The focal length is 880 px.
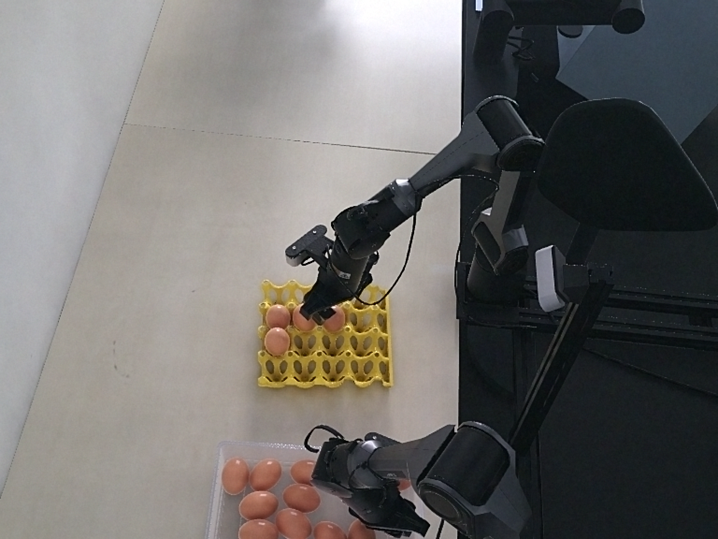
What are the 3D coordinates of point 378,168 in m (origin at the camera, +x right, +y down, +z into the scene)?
(0.039, -0.204, 1.778)

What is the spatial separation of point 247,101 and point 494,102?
78.5 centimetres

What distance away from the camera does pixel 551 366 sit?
1206 mm

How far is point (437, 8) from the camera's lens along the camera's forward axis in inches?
82.57

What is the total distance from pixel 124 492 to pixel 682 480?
89.0 centimetres

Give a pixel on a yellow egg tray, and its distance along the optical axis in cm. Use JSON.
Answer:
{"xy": [303, 378], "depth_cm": 147.9}

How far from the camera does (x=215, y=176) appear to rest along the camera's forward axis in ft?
5.699

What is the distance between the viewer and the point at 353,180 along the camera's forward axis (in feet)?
5.760

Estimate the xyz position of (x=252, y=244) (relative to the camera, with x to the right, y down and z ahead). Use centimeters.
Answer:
(-19.9, -4.6, 164.4)

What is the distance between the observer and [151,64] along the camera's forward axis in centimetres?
191.6

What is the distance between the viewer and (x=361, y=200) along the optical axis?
1725mm

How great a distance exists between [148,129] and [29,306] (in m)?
0.556

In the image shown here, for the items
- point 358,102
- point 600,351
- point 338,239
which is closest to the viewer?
point 338,239

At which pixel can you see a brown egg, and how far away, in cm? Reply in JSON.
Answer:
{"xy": [231, 473], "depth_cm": 132.6}

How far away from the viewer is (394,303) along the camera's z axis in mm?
1586

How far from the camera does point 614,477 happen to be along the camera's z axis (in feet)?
4.665

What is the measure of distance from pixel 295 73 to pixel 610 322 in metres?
0.865

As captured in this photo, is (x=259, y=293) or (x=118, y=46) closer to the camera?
(x=259, y=293)
